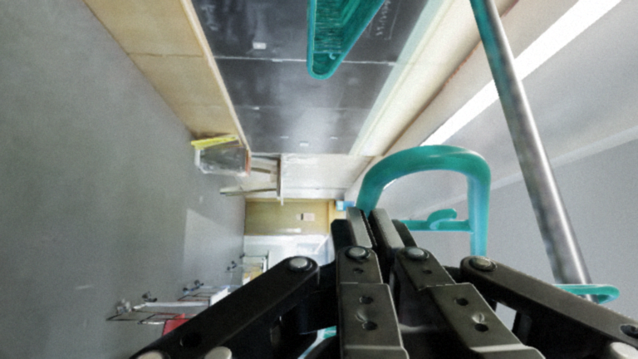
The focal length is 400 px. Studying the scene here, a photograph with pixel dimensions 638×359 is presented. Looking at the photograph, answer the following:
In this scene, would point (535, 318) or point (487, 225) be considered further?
point (487, 225)

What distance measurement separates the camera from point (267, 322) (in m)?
0.096

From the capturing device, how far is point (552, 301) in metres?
0.101

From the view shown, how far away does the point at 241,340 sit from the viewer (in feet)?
0.293

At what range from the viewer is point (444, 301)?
9.2 cm

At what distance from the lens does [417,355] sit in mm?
83

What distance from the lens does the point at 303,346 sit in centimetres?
11.4

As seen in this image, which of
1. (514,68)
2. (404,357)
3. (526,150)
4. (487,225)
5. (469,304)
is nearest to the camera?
(404,357)

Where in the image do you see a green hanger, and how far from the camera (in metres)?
[380,175], 0.136 metres

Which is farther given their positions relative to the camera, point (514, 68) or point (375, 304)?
point (514, 68)

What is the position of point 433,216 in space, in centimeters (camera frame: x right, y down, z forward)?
(5.0, 1.6, 17.3)

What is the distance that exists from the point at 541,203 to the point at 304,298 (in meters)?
0.318

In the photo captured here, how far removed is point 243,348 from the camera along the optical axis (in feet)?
0.298

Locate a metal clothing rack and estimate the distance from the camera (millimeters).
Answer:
[501, 64], 434 millimeters

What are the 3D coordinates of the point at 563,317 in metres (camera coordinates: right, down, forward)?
(0.059, 0.033, 0.096)

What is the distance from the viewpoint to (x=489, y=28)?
0.462 metres

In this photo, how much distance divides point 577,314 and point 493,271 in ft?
0.074

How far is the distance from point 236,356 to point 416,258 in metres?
0.058

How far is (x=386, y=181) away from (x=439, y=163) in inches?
0.74
